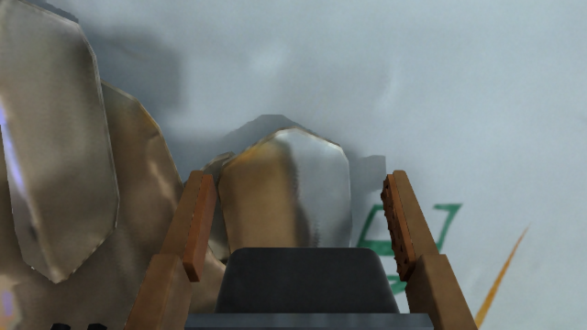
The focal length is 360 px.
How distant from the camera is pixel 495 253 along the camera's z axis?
150 mm

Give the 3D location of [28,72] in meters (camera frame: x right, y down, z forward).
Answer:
(-0.079, -0.028, 0.109)

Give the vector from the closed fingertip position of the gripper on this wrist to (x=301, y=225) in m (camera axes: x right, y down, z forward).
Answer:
(0.001, 0.016, 0.009)

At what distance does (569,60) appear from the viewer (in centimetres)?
11.6

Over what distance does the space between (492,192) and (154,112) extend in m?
0.132

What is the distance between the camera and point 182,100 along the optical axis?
0.136 m

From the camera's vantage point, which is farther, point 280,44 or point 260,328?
point 280,44

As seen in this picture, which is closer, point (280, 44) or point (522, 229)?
point (280, 44)

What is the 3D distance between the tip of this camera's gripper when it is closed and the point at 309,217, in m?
0.016

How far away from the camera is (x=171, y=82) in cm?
13.3

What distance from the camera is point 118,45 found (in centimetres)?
12.4

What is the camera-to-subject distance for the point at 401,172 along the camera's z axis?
0.126 m

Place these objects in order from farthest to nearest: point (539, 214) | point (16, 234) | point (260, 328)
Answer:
point (539, 214) → point (16, 234) → point (260, 328)

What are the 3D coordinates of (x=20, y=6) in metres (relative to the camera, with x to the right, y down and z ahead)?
(-0.079, -0.046, 0.105)

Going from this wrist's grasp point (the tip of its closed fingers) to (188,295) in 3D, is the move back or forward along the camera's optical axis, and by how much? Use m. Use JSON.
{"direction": "back", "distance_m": 0.023}

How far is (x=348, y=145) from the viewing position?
5.28 inches

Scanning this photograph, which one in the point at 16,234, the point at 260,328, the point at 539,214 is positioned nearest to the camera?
the point at 260,328

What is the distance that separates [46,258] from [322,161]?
0.098 m

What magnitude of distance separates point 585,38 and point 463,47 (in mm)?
37

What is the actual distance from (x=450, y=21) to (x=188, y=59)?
8.7 cm

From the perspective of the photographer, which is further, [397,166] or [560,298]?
[560,298]

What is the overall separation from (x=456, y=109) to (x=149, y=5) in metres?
0.108

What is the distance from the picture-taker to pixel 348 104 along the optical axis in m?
0.127

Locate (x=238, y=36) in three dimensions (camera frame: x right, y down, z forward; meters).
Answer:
(-0.018, -0.043, 0.120)

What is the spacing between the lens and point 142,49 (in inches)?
4.89

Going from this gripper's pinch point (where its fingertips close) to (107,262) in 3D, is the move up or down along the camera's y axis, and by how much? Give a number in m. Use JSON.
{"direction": "down", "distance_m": 0.029}

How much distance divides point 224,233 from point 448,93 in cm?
9.9
